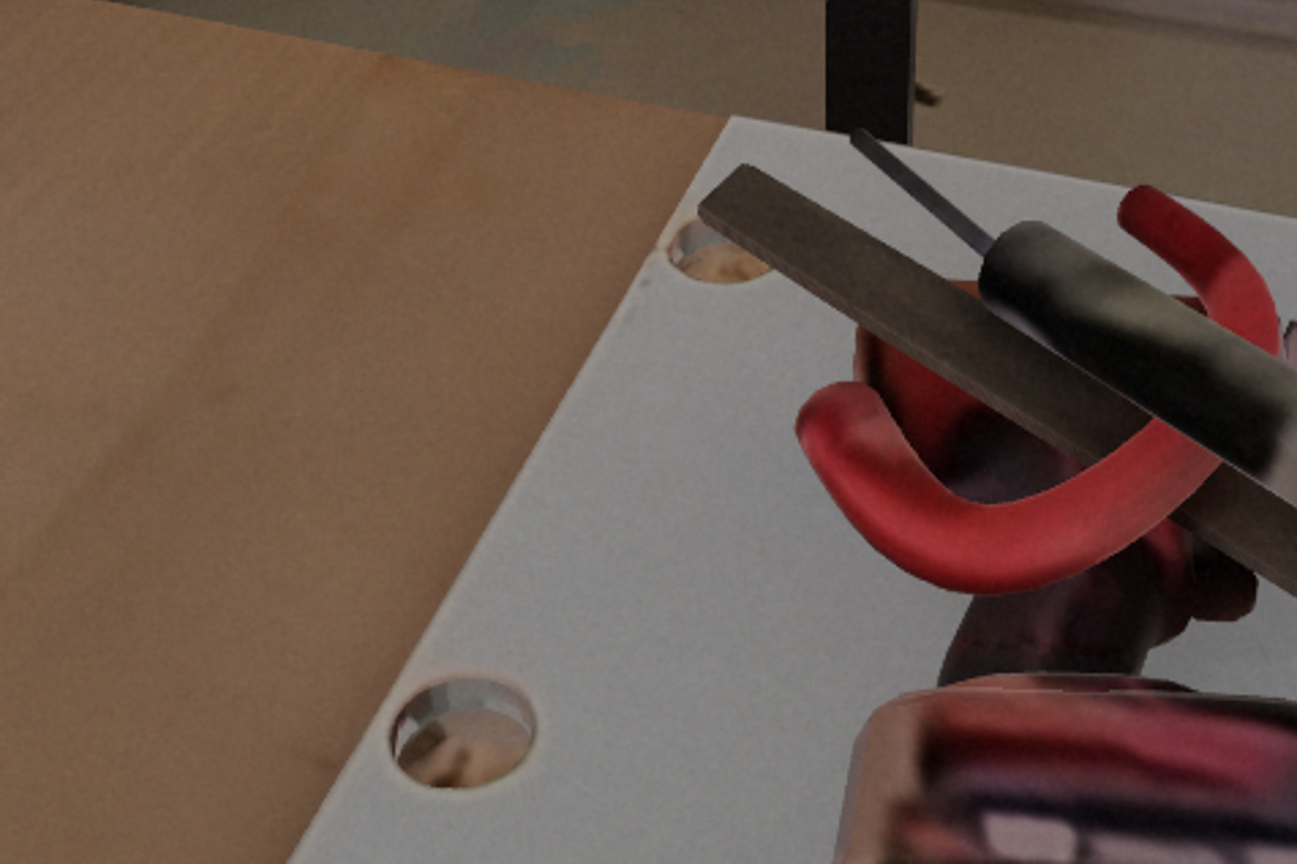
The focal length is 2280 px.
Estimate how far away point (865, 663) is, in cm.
58.9
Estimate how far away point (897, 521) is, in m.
0.54
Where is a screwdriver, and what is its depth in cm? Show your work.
Pixel: (1025, 271)
Edges: (1076, 367), (1135, 275)
Span in the image = sqrt((1135 - 1076)**2 + (367 - 275)**2) = 109 px
Real span ~ 2.7 cm
Depth = focal length * real span / span in the image = 2280 * 2.7 / 109 = 56.5 cm
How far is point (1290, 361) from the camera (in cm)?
60.4
